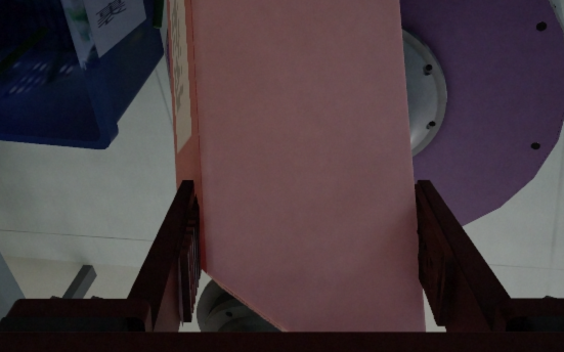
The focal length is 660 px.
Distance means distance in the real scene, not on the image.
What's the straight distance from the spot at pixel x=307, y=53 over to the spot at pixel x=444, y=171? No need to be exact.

About 81 centimetres apart.

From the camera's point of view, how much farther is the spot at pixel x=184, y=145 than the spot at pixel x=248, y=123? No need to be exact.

Roughly 5 centimetres farther from the camera.

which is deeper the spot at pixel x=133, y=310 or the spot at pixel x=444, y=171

Looks like the spot at pixel x=444, y=171.

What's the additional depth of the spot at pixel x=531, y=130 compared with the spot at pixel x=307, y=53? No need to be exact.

70 centimetres behind.

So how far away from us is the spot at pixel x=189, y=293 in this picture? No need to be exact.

About 17 centimetres from the camera.

